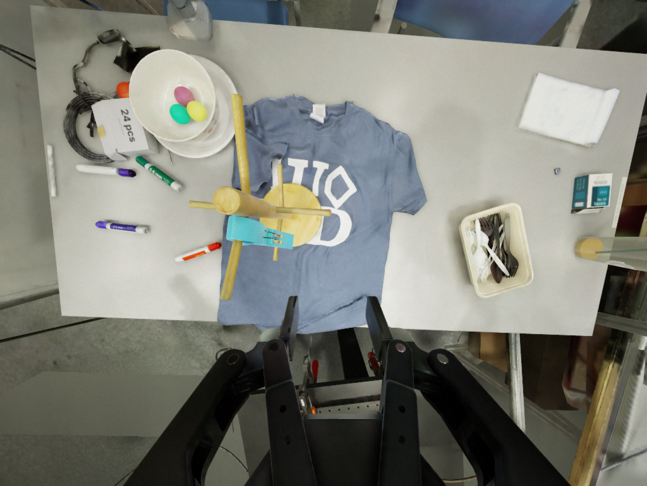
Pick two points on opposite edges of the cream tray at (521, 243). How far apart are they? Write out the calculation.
Actual span ≈ 22.3 cm
Opposite edges: (487, 209), (506, 292)
Span in the image = sqrt((506 - 487)^2 + (292 - 209)^2) = 85 px
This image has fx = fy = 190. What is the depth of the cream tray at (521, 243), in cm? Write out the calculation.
Distance = focal length * actual span / span in the image = 190 * 22.3 / 85 = 49.8 cm
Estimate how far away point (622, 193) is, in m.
0.515
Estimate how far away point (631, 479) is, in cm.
64.3
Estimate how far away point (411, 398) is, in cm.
7.4
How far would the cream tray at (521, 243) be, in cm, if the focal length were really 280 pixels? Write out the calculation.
Distance = focal length * actual span / span in the image = 280 * 22.3 / 85 = 73.5 cm
